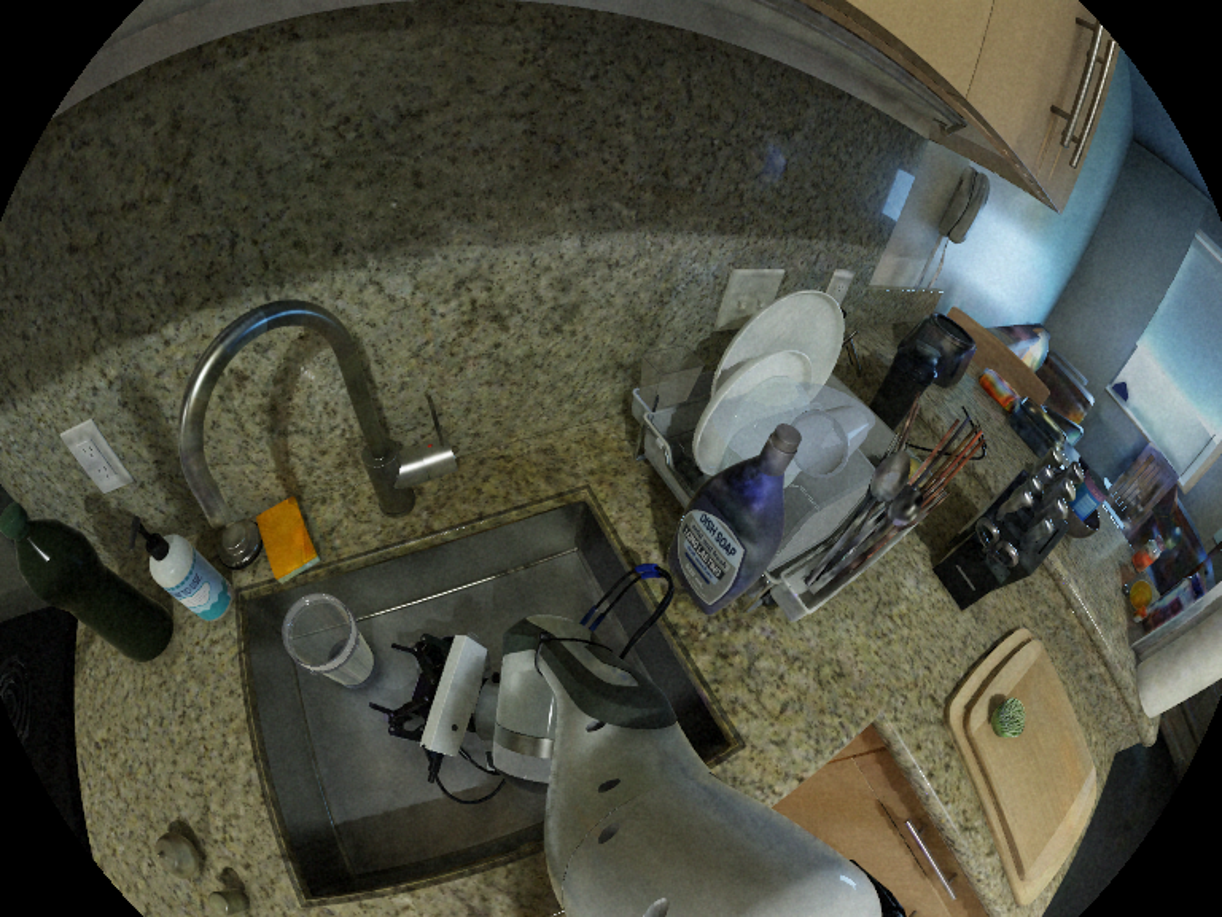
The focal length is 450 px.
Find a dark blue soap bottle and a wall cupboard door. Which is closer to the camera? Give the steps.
Dark blue soap bottle: pixel (753, 522), depth ≈ 40.4 cm
Wall cupboard door: pixel (979, 104), depth ≈ 18.2 cm
Comparison: 18.2 < 40.4
Answer: wall cupboard door
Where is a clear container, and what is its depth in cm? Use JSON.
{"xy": [317, 632], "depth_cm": 50.0}
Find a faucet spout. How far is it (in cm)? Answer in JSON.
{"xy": [204, 368], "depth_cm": 23.1}
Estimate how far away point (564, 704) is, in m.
0.254
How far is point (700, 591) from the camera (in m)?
0.507
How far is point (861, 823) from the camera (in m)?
0.532
